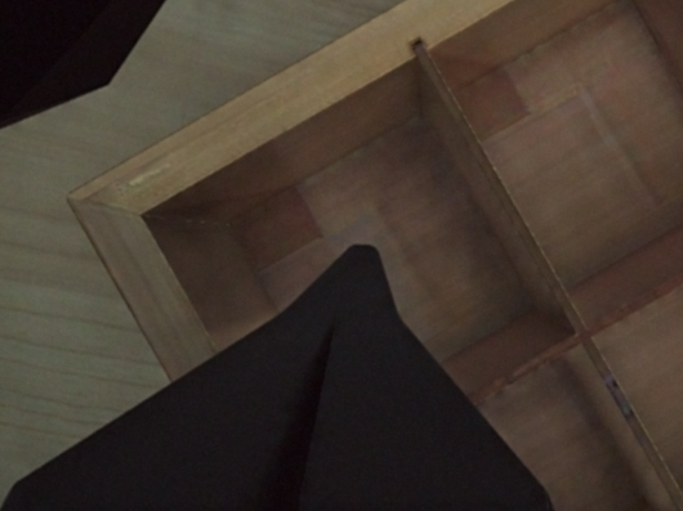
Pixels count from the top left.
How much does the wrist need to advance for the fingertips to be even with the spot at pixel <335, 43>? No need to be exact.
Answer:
5 cm
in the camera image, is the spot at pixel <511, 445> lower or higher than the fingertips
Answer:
lower
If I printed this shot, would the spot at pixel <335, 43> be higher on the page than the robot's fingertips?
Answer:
yes
